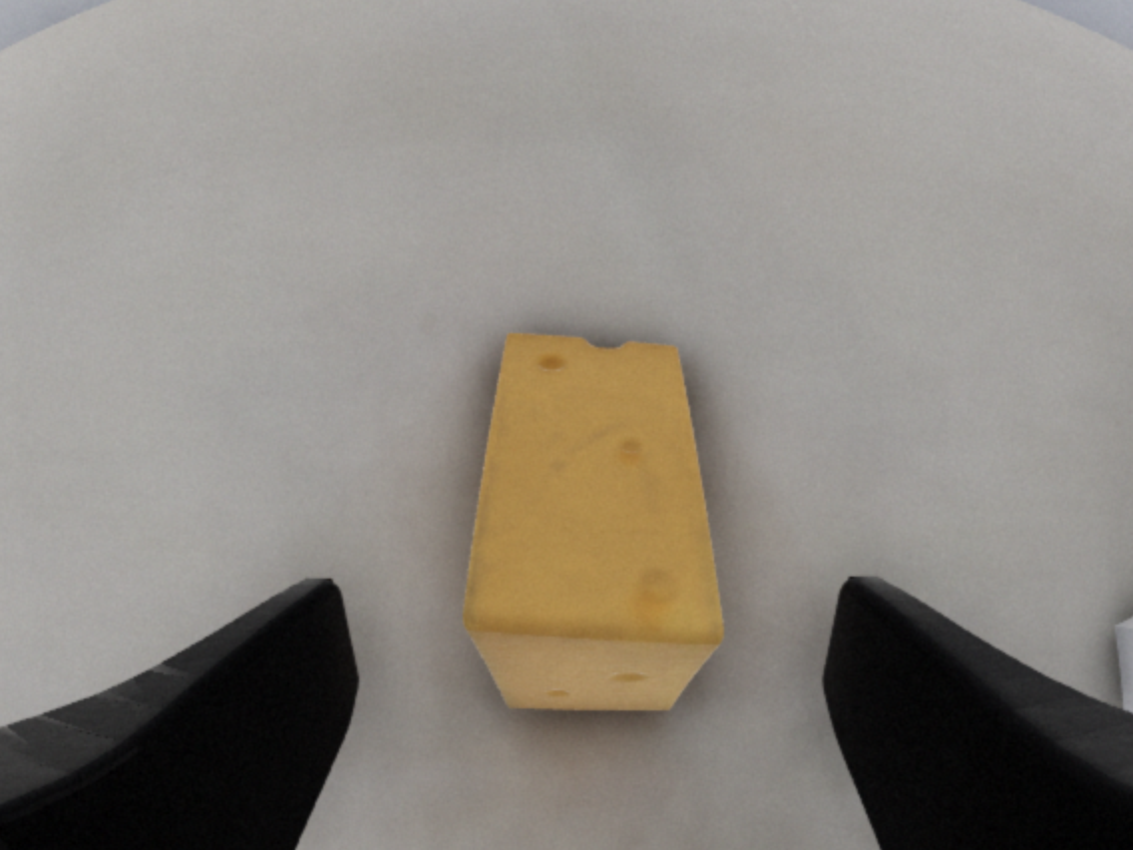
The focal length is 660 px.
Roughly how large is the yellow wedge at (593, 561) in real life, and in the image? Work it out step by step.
True size ≈ 6.8 cm
Endpoints: (593, 345), (593, 709)
Size in the image = 709 - 345 = 364 px
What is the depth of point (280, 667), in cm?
7.4
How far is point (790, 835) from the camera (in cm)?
12.5
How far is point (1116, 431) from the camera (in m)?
0.130
